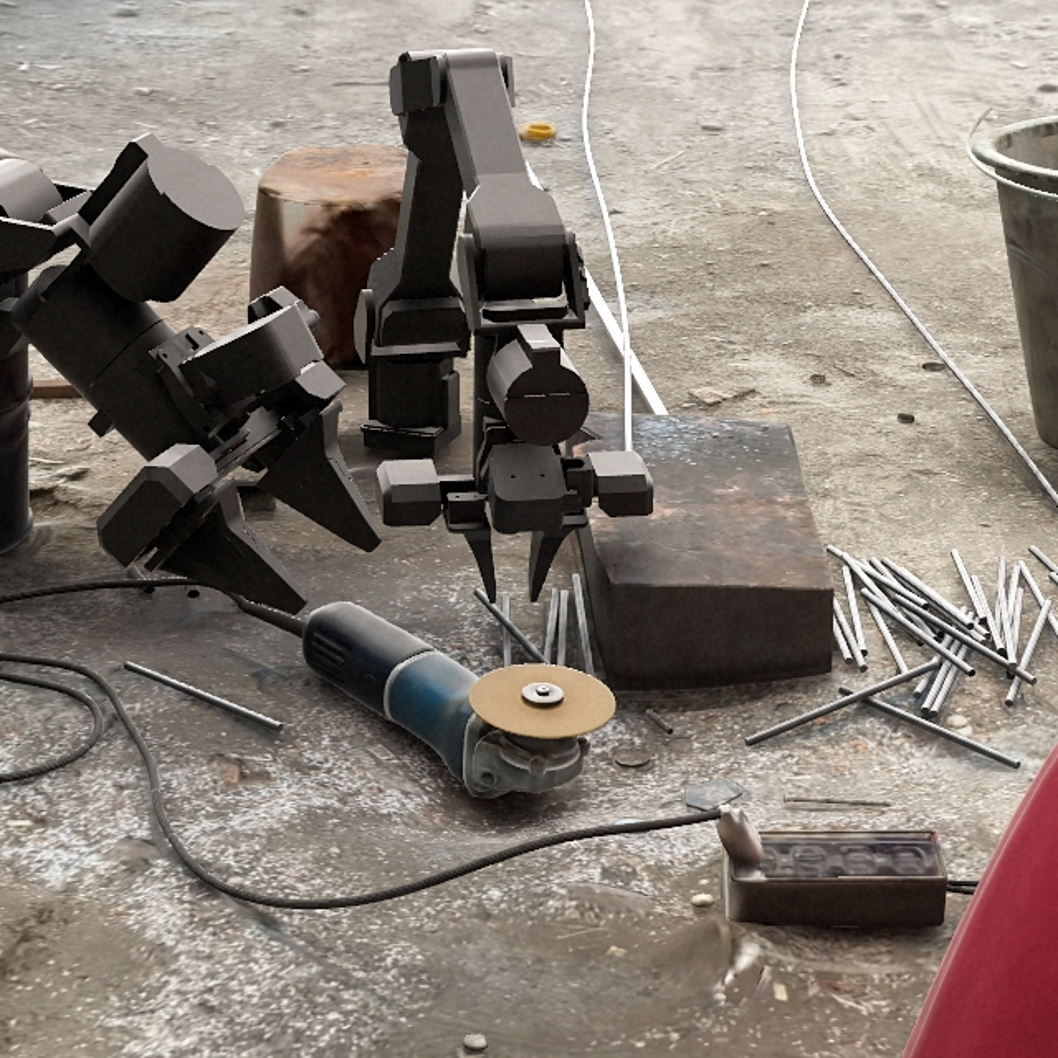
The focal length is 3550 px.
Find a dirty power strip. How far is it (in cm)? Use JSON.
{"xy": [789, 872], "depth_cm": 205.1}
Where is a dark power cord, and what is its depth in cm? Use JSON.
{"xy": [15, 658], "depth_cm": 241.5}
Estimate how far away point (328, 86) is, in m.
4.001
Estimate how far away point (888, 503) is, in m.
2.726
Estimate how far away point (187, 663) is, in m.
2.417
